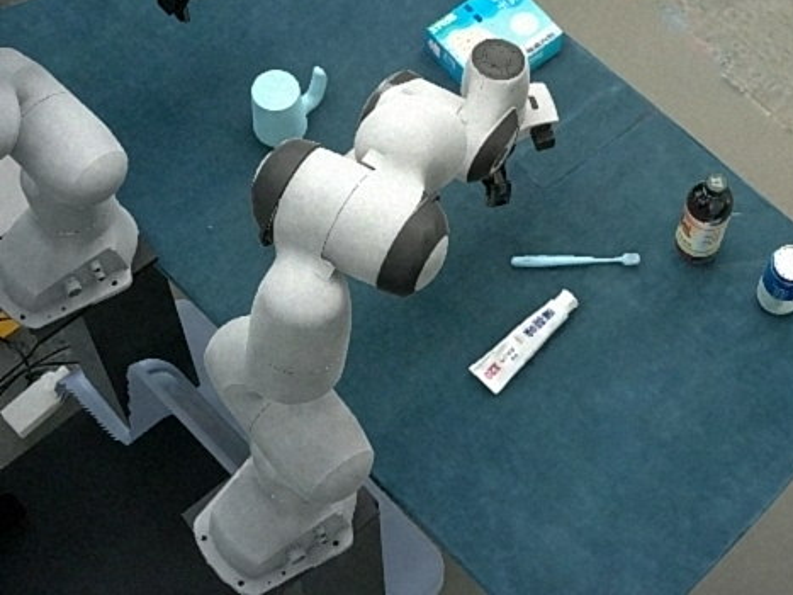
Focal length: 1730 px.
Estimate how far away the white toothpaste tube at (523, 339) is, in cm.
246.0
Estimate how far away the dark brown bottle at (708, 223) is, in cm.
249.9
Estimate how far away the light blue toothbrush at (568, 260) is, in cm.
252.1
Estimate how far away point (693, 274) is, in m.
2.54
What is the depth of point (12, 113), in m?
2.07
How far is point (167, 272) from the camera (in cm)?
249.7
